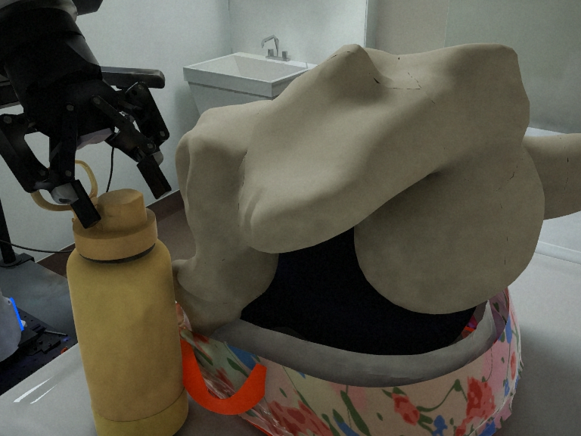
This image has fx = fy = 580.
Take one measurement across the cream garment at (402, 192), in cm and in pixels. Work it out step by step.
True size ≈ 21.9 cm
Opposite edges: (389, 53), (414, 311)
Size in the image = √((414 − 389)² + (311 − 53)²) = 259 px
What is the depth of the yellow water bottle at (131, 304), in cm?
49.6
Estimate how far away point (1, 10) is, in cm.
45.0
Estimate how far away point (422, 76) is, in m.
0.45
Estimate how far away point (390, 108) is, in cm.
39.9
